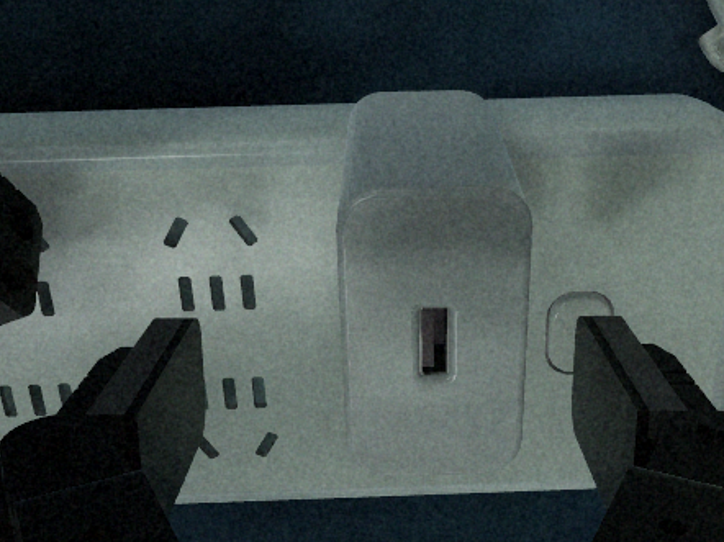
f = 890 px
- sideways move to the spot at x=203, y=346 (m): left 0.040
- axial distance tip to the spot at x=225, y=311 (m): 0.038
- fingertips to the spot at x=203, y=346 along approach axis (m): 0.039
- gripper lateral delta to the spot at x=225, y=311 (m): left 0.035
